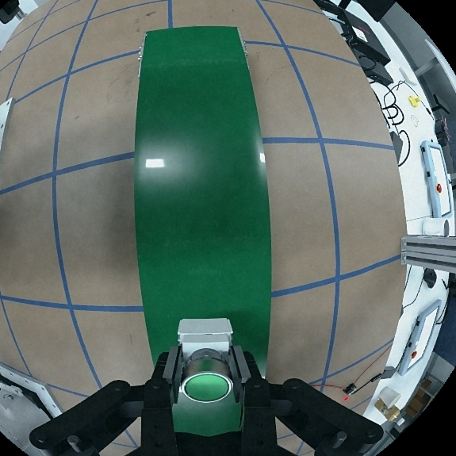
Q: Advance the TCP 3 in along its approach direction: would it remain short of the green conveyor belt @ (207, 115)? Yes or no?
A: yes
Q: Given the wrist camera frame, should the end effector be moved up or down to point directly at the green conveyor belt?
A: up
